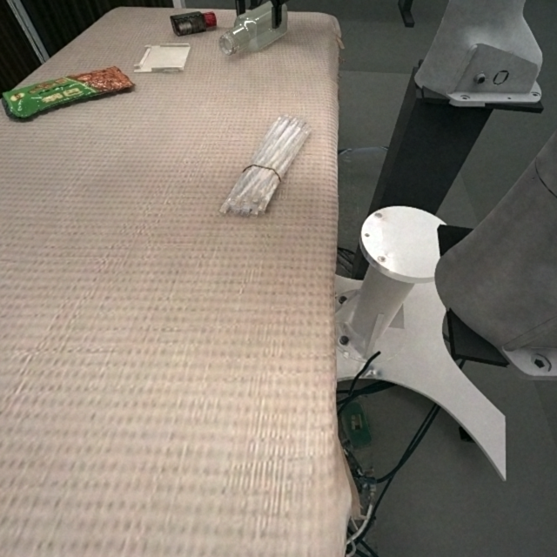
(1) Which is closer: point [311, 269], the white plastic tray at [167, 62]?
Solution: point [311, 269]
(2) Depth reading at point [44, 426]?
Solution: 25.8 cm
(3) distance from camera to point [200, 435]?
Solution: 25.4 cm
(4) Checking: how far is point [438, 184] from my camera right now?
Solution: 72.1 cm
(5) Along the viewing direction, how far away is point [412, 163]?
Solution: 69.2 cm
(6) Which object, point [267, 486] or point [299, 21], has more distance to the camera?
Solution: point [299, 21]
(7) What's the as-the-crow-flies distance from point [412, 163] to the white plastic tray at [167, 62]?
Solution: 57.2 cm
